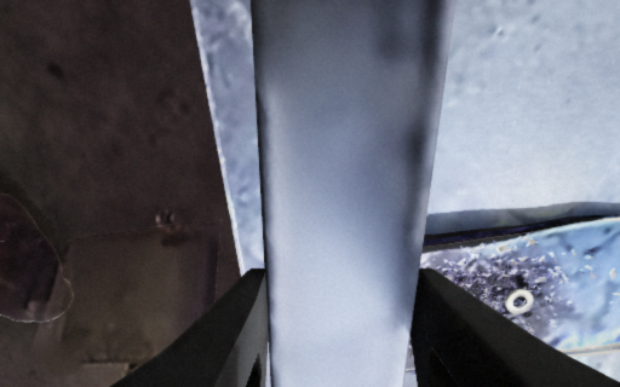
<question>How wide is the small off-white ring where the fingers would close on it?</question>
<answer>The small off-white ring has a width of 17 mm.</answer>
